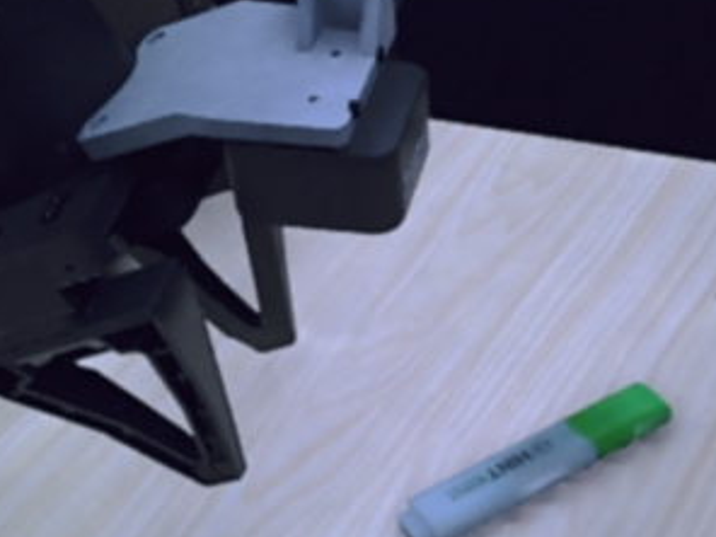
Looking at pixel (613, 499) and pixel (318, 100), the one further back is pixel (613, 499).
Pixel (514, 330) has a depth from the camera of 652 mm.
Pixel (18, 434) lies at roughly 651 mm from the camera.
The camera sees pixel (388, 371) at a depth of 644 mm.
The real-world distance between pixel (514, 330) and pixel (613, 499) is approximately 119 mm.
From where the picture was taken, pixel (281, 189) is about 333 mm away.
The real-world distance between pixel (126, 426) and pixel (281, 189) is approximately 96 mm.
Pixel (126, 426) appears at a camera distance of 392 mm.
